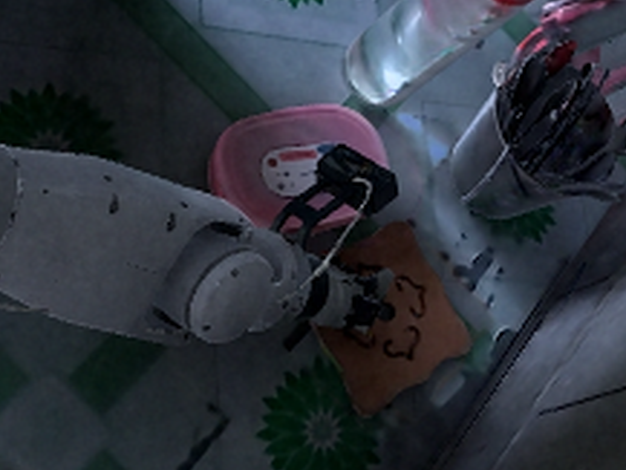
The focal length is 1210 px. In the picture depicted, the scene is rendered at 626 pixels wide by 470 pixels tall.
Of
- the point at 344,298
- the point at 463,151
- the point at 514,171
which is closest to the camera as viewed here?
the point at 344,298

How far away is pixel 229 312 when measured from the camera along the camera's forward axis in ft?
2.905

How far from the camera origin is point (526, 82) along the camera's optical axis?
1.090m

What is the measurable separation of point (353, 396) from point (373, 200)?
19.5cm

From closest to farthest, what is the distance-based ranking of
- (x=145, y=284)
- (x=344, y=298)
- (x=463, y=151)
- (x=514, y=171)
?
(x=145, y=284) < (x=344, y=298) < (x=514, y=171) < (x=463, y=151)

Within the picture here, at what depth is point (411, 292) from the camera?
115.6cm

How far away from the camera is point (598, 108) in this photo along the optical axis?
117.6 cm

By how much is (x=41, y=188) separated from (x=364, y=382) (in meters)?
0.432

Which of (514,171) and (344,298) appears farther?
(514,171)

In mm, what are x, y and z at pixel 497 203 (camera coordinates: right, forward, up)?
(181, 1181, 31)

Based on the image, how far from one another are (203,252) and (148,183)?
0.074 m

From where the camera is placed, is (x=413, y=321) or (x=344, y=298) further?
(x=413, y=321)

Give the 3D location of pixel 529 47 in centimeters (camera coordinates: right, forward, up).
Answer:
(23.9, 132.0, 20.8)

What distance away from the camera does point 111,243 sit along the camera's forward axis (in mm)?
805

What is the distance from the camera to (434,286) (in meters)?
1.169

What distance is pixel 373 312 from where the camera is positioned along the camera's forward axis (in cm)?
105.1

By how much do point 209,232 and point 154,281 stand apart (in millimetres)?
74

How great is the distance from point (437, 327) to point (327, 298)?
7.10 inches

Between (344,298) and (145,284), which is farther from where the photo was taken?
(344,298)

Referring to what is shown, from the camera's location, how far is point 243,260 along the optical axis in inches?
34.75

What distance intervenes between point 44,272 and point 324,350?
0.376 metres

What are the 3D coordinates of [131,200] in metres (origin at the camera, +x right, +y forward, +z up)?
(-0.116, 0.808, 0.023)

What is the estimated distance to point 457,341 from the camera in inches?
45.77
